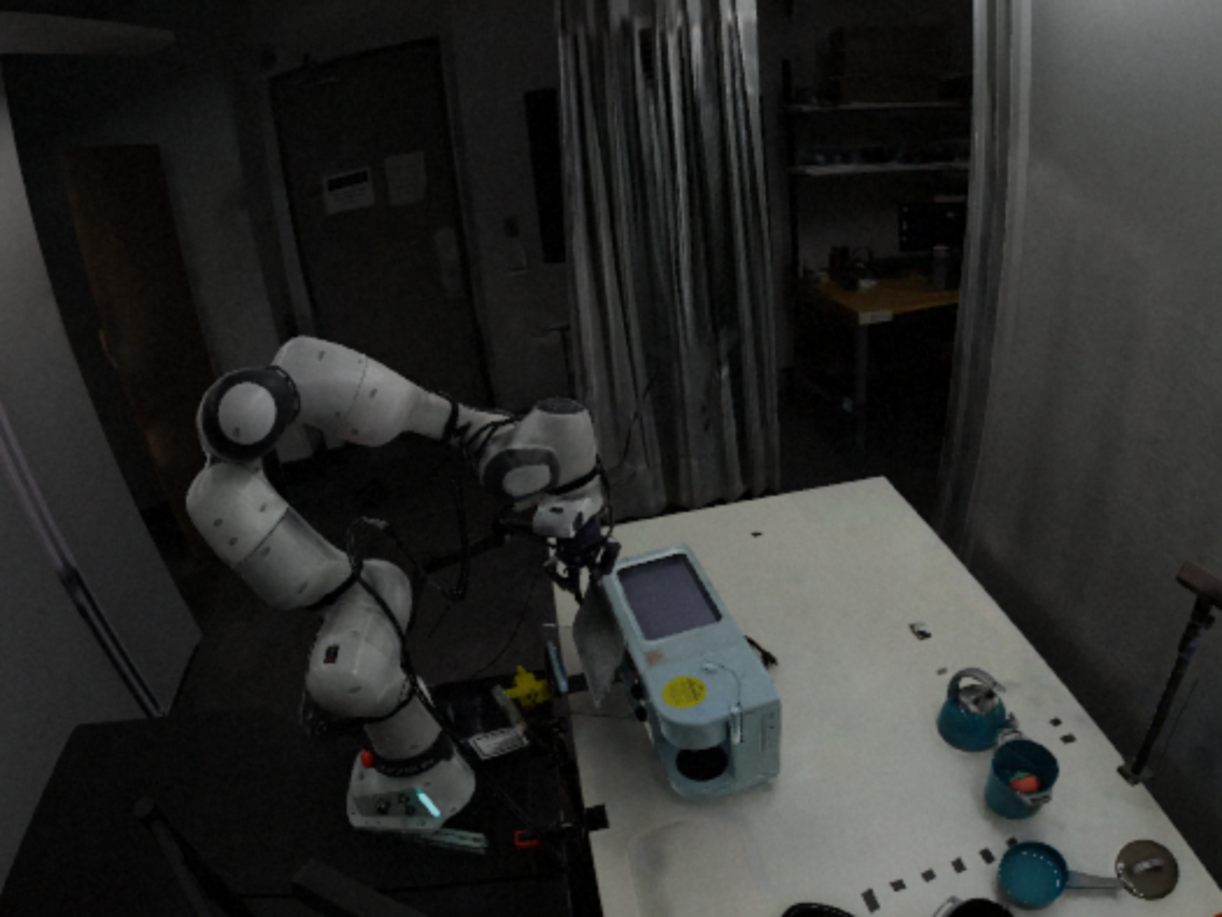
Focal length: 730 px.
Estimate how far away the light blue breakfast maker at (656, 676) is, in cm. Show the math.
Real size ≈ 39.0 cm
Opposite edges: (609, 600), (731, 795)
Apparent size = √((731 - 609)² + (795 - 600)²) = 230 px
Depth = focal length × real size / apparent size = 730 × 39.0 / 230 = 123.8 cm
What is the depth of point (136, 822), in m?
1.04
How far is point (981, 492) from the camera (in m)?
1.94
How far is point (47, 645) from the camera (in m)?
1.67
